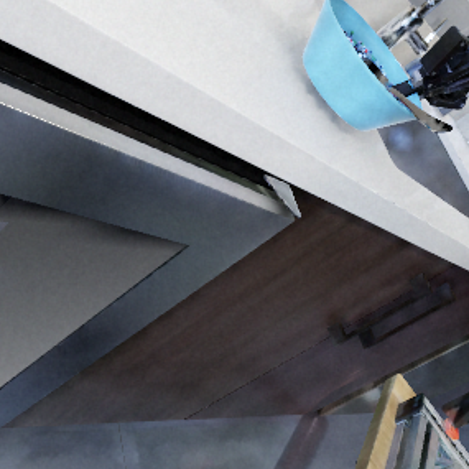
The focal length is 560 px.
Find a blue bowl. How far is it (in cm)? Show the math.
Pixel: (367, 106)
Opposite edges: (316, 20), (394, 124)
Size in pixels = √((394 − 316)² + (124 − 20)²) = 130 px
Real size ≈ 14.4 cm
Distance from the camera = focal length × real size ÷ size in pixels = 560 × 14.4 ÷ 130 = 62.0 cm
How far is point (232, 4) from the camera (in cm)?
60.1
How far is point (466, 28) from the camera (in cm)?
134.9
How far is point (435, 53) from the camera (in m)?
0.686
